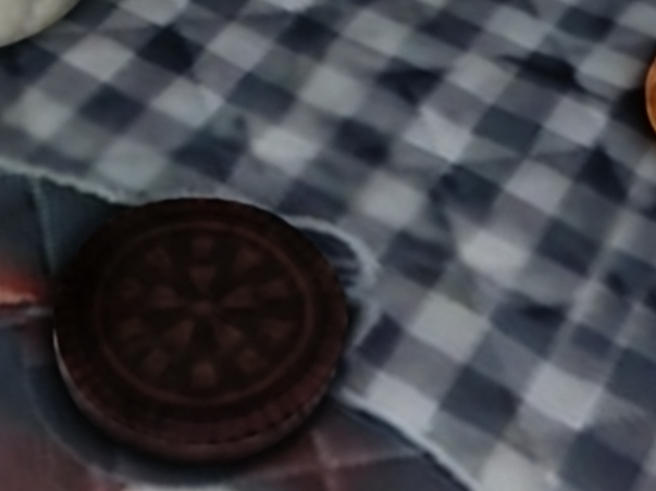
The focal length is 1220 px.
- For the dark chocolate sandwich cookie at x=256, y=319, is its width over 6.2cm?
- no
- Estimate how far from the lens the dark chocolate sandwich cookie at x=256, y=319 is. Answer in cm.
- about 19.2cm
